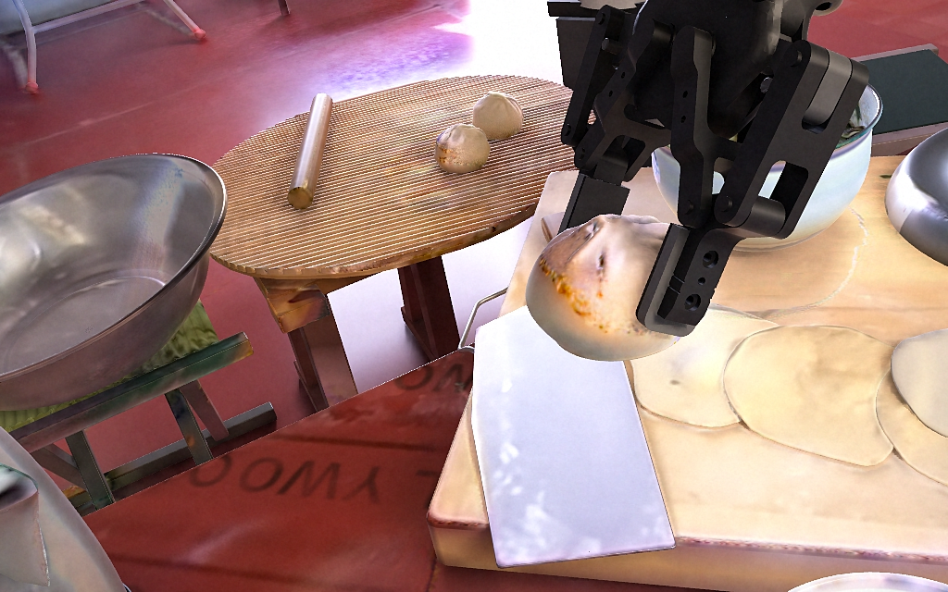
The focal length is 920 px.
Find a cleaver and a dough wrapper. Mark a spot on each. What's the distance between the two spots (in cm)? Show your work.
Cleaver: at (544, 464), depth ≈ 49.5 cm
Dough wrapper: at (834, 390), depth ≈ 50.4 cm
Difference across the image ≈ 16.4 cm
Depth difference = 50.4 - 49.5 = 0.9 cm
Total distance = √(difference across the image² + depth difference²) = √(16.4² + 0.9²) = 16.4 cm
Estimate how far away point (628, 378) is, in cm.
54.0
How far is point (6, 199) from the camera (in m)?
1.022
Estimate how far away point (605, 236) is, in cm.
33.6
